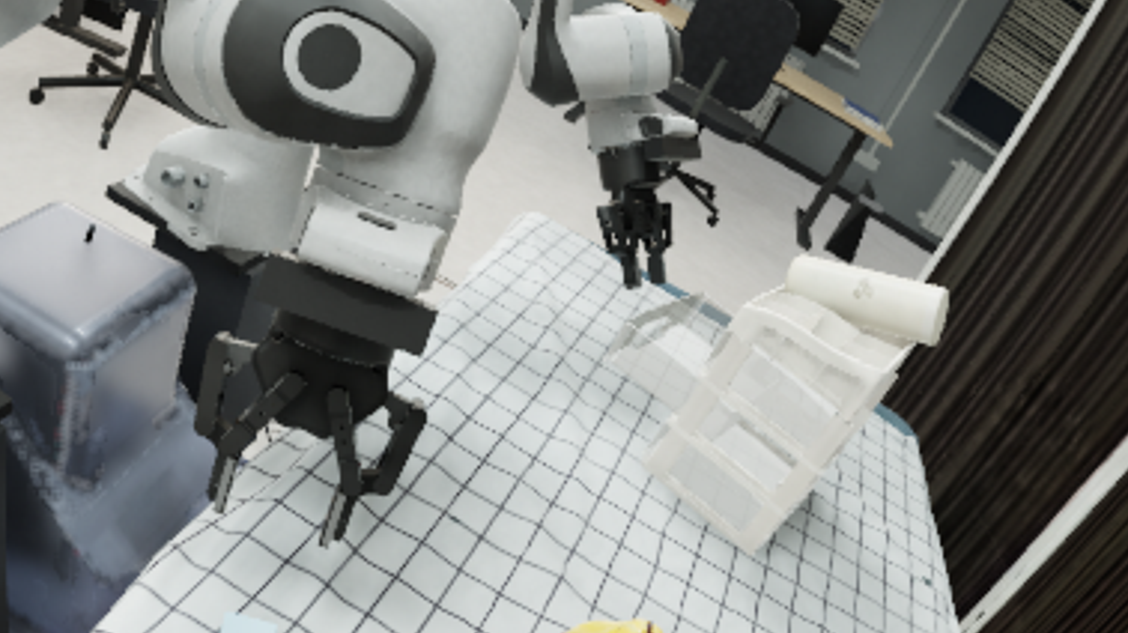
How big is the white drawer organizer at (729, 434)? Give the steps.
Actual size ≈ 25.1 cm
Edge pixels: (659, 480), (804, 298)
Size in pixels = √((804 - 659)² + (480 - 298)²) = 233 px
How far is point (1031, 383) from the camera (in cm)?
138.7
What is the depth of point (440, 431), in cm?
85.1
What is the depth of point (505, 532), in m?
0.787
